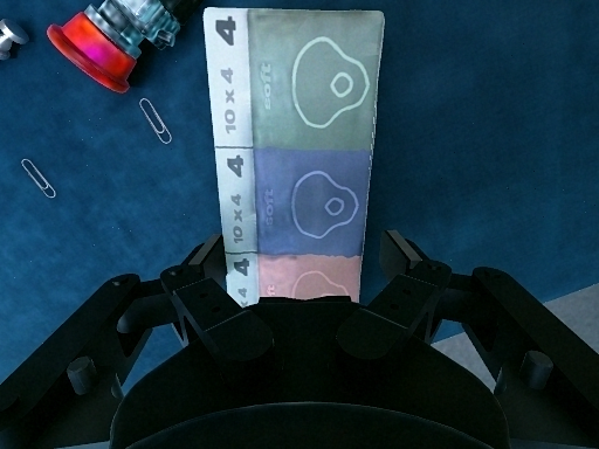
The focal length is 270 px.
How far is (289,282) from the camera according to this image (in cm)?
14.8

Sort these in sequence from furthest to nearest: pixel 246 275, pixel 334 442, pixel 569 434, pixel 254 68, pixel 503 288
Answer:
1. pixel 246 275
2. pixel 254 68
3. pixel 503 288
4. pixel 569 434
5. pixel 334 442

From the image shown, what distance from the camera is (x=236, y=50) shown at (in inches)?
4.36

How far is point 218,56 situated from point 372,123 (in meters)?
0.072

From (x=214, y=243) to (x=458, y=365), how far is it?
10.8 cm

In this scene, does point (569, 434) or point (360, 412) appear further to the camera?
point (569, 434)

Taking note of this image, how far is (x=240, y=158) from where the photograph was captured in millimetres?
125

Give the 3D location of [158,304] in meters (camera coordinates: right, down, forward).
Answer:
(-0.053, 0.030, 0.101)

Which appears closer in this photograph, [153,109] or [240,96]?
[240,96]

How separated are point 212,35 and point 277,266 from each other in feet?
0.358

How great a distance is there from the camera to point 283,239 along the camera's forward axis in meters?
0.140

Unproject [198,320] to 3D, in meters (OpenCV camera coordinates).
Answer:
(-0.027, 0.026, 0.071)

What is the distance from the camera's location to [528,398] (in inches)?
2.42

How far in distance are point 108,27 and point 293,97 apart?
9.7 cm

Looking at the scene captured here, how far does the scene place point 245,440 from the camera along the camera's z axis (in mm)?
25

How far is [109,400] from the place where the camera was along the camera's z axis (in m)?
0.064

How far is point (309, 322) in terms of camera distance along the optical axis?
0.078 m
